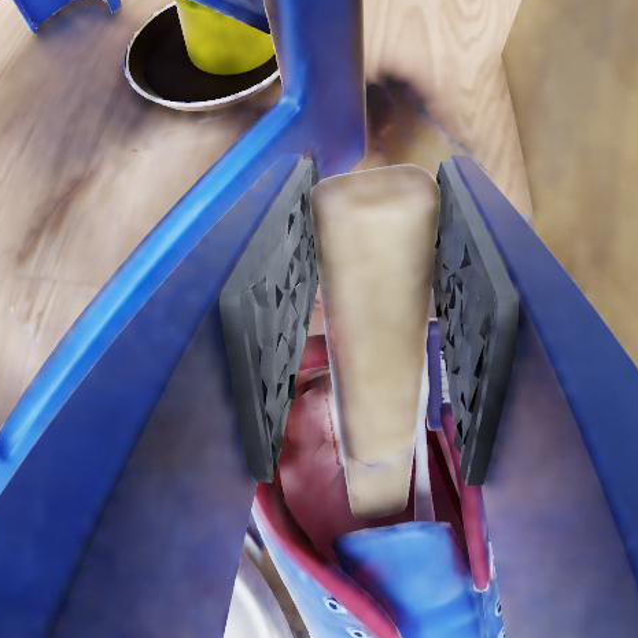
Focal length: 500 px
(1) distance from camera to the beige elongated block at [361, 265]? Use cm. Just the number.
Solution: 8.2
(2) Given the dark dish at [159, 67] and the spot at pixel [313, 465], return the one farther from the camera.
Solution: dark dish at [159, 67]
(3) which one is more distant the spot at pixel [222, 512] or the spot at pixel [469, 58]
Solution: spot at pixel [469, 58]
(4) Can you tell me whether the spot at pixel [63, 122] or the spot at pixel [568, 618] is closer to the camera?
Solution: spot at pixel [568, 618]
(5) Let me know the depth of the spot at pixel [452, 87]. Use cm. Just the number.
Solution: 28.1
